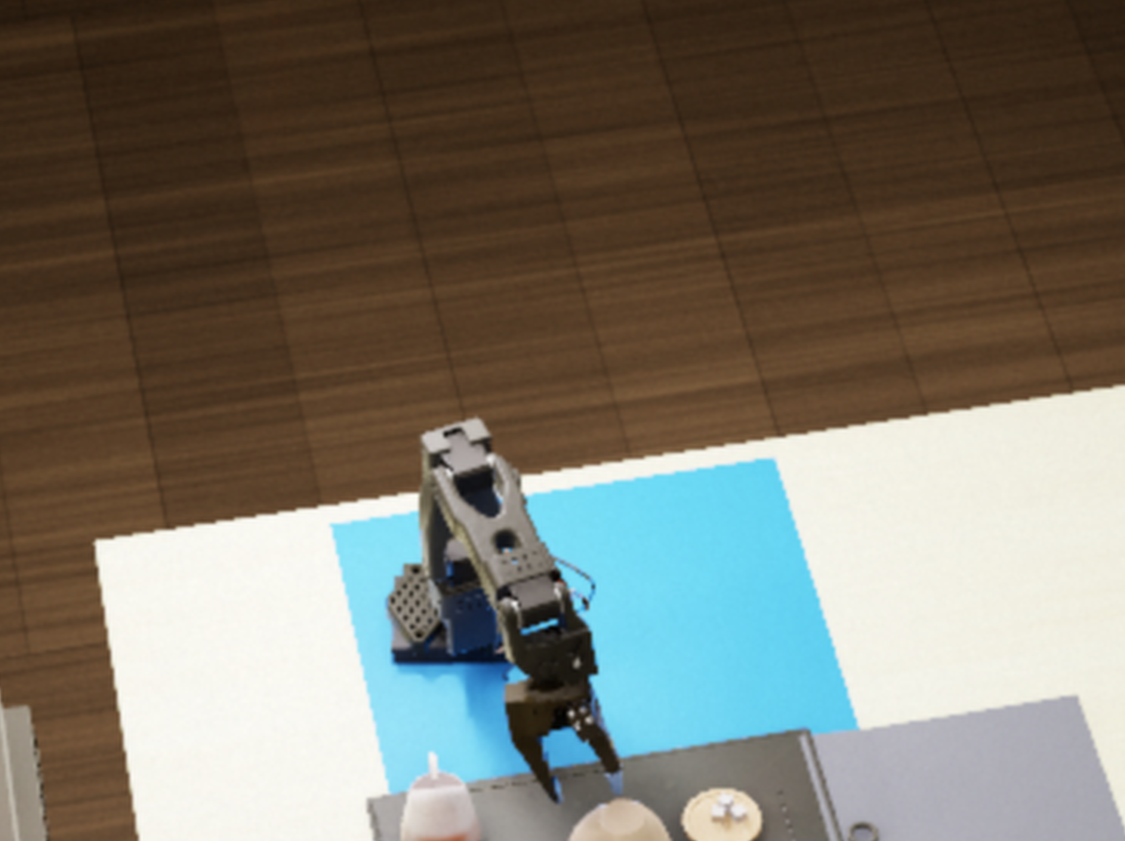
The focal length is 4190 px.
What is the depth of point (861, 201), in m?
4.807
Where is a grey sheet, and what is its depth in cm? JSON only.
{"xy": [938, 796], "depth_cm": 331.3}
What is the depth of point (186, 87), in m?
4.924
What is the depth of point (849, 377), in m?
4.634
